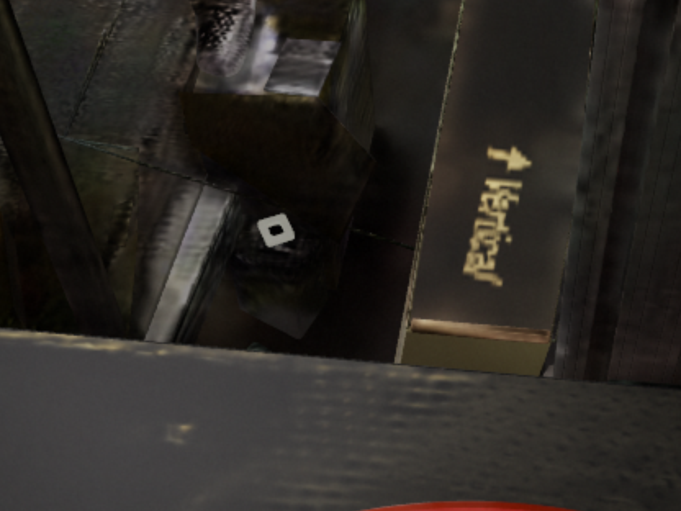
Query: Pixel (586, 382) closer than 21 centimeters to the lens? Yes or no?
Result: No.
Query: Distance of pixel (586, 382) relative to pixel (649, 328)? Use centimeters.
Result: 6.4 centimeters.
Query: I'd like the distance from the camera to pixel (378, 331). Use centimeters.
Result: 123.2 centimeters.
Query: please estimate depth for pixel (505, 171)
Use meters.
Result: 0.413 meters.
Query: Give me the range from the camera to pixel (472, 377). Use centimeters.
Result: 26.8 centimeters.
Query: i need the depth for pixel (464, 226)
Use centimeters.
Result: 39.6 centimeters.
